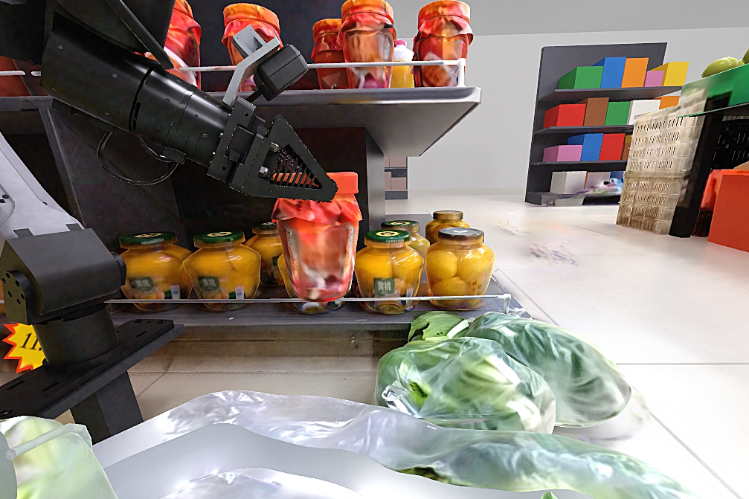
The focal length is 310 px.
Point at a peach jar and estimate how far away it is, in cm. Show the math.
Pixel: (448, 263)
Opposite edges: (425, 262), (494, 262)
Size in pixels = 494 - 425 = 69 px
Real size ~ 12.2 cm
Distance = focal length * real size / size in pixels = 310 * 12.2 / 69 = 54.8 cm
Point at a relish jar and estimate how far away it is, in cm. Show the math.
Pixel: (328, 269)
Opposite edges: (281, 242), (357, 234)
Size in pixels = sqrt((357 - 281)**2 + (242 - 234)**2) = 76 px
Real size ~ 7.9 cm
Distance = focal length * real size / size in pixels = 310 * 7.9 / 76 = 32.2 cm
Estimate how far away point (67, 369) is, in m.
0.339
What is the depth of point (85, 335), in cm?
34.4
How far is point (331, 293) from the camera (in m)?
0.334
